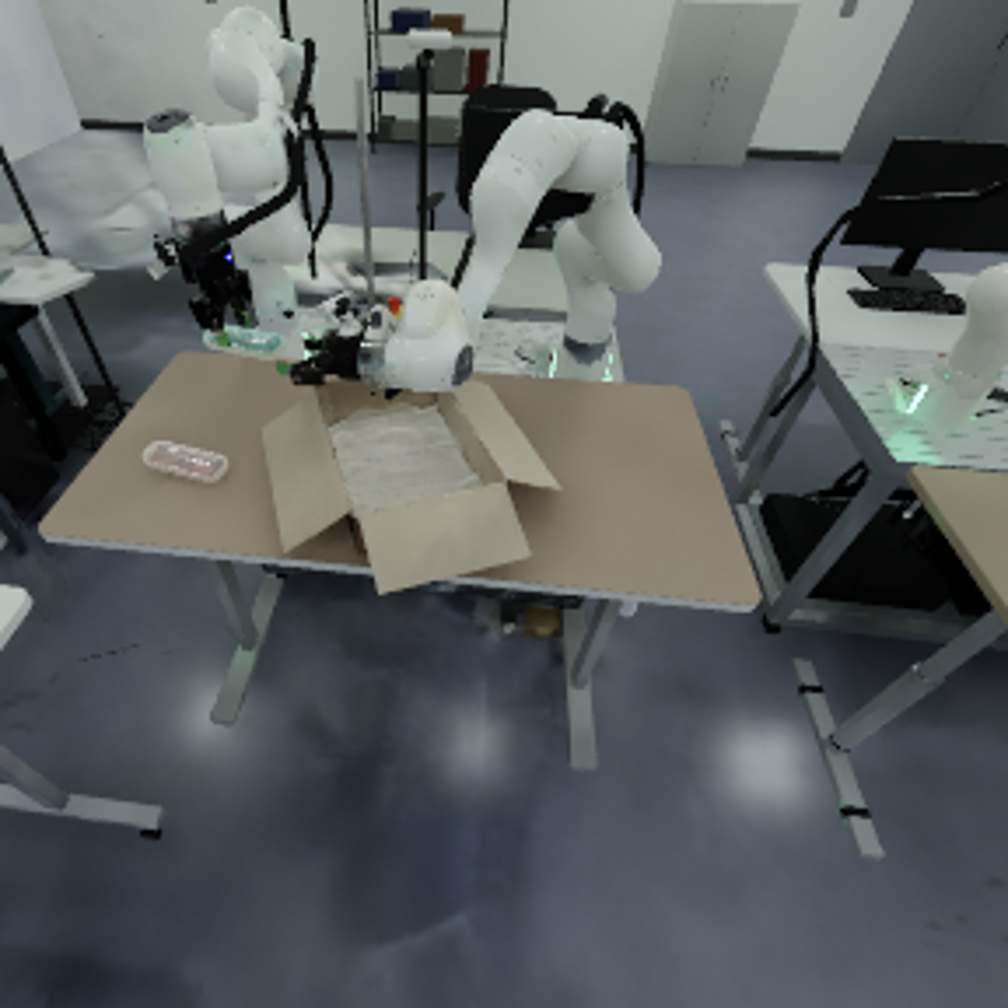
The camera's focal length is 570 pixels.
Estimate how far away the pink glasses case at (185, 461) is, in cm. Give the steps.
Actual size ≈ 16.8 cm
Edges: (143, 451), (227, 471)
Size in pixels = sqrt((227 - 143)^2 + (471 - 451)^2) = 86 px
Depth = focal length * actual size / size in pixels = 570 * 16.8 / 86 = 111.3 cm
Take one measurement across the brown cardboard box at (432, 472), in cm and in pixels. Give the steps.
Actual size ≈ 46.8 cm
Edges: (273, 501), (534, 454)
Size in pixels = sqrt((534 - 273)^2 + (501 - 454)^2) = 265 px
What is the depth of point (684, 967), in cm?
126.2
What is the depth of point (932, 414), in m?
1.395
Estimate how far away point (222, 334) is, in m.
1.025
